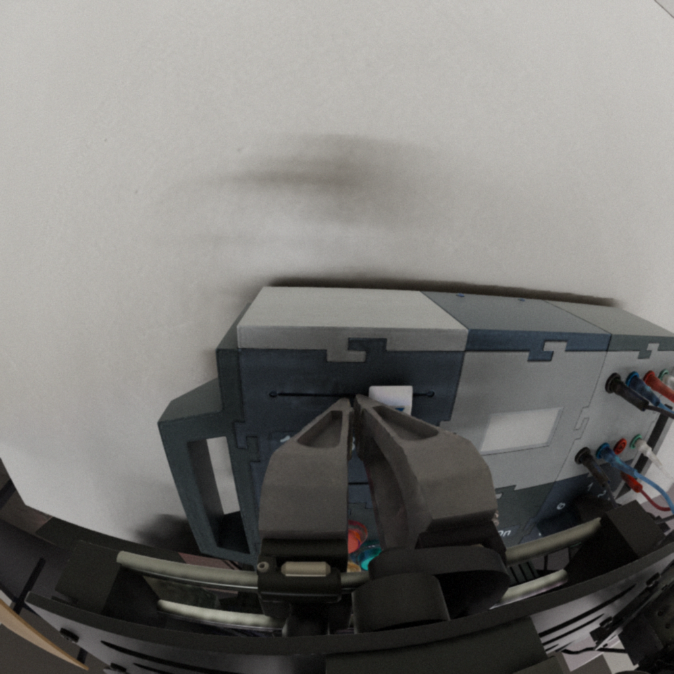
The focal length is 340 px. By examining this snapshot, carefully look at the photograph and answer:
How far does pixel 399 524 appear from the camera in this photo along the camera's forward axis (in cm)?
10.2

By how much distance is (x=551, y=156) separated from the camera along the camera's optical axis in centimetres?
19.1

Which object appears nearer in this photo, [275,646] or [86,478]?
[275,646]

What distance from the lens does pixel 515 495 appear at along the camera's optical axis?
0.613 ft

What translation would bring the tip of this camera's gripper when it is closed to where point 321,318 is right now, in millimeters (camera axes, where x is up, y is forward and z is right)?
(43, 6, -13)

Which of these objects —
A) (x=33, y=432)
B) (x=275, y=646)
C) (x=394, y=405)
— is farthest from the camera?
(x=33, y=432)

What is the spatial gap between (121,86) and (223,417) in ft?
0.77

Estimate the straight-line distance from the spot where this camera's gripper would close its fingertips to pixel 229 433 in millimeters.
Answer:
61

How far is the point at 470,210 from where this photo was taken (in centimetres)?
20.5

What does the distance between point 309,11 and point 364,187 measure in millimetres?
135

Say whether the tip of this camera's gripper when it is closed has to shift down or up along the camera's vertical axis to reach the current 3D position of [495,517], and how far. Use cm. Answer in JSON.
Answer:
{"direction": "down", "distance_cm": 8.5}

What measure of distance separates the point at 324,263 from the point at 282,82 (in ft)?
0.41

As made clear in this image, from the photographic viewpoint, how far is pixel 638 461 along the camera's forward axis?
211mm

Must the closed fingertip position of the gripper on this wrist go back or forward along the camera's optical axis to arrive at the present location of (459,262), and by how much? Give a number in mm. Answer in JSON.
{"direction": "forward", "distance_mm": 76}

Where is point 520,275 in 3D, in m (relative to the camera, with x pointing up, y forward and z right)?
(0.046, 0.223, 0.136)

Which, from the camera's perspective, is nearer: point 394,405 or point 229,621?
point 229,621

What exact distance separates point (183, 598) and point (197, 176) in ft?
1.07

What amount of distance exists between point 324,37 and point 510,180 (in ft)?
0.52

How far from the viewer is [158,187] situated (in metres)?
0.19

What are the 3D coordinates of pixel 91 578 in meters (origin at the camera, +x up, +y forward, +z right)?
(-0.053, 0.046, -0.054)

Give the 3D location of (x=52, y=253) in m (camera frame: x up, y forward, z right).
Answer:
(0.065, 0.191, -0.221)

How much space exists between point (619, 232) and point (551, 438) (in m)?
0.20

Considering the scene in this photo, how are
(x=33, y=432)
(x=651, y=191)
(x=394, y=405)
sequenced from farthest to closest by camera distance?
1. (x=33, y=432)
2. (x=651, y=191)
3. (x=394, y=405)

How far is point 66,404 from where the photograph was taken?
237 millimetres

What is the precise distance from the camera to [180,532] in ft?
0.98

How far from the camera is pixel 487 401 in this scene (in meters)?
0.16

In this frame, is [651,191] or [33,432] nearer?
[651,191]
